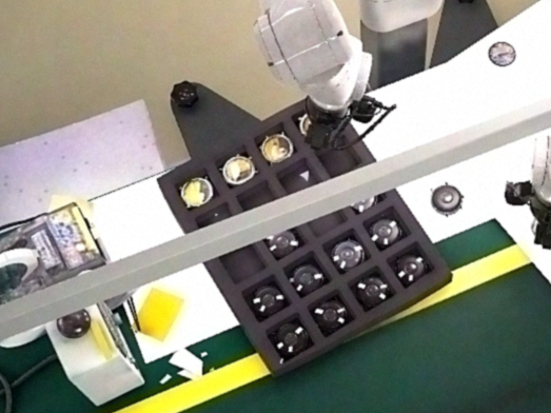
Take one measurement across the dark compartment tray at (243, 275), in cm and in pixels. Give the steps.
Real span ≈ 33.8 cm
Edges: (238, 321), (420, 224)
Span in pixels = √((420 - 238)² + (321 - 224)²) = 206 px
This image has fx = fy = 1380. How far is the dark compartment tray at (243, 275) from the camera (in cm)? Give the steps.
Depth = focal length · real span / span in pixels = 1380 · 33.8 / 206 = 226.4 cm
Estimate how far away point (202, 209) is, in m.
2.307
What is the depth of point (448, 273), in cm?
228.5
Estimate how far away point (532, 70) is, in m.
2.494
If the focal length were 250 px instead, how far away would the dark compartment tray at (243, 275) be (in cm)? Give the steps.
Depth = focal length · real span / span in pixels = 250 · 33.8 / 206 = 41.0 cm
